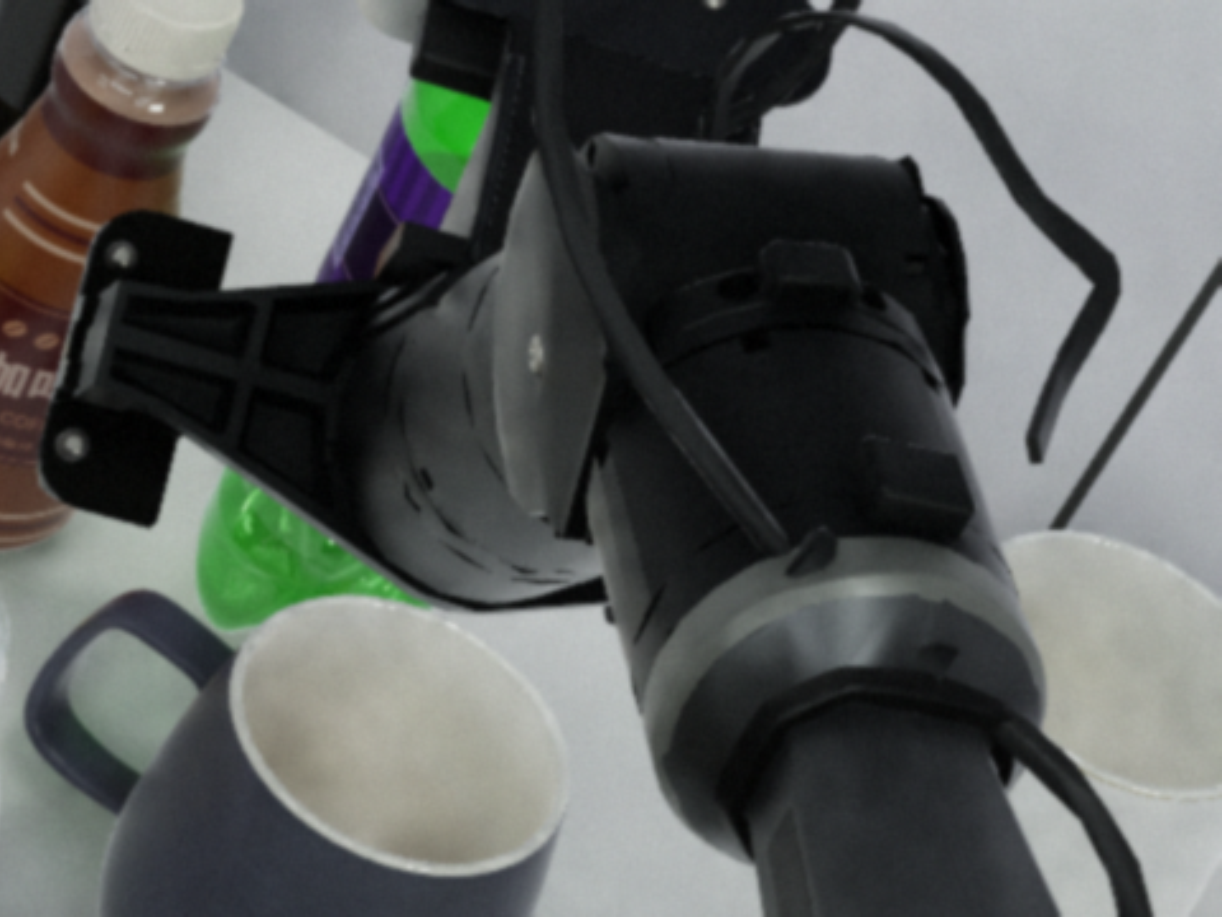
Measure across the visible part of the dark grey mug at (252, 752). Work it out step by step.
Physical size ≈ 12.3 cm
Opposite edges: (38, 752), (567, 752)
Size in the image = 567 - 38 = 529 px
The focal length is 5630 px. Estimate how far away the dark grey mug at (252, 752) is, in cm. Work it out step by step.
Distance from the camera = focal length · physical size / size in the image = 5630 · 12.3 / 529 = 130.9 cm
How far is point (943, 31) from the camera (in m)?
1.389
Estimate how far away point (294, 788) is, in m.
1.281
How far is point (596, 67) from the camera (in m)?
0.971
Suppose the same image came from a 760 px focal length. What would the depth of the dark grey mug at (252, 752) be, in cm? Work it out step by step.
Distance from the camera = focal length · physical size / size in the image = 760 · 12.3 / 529 = 17.7 cm
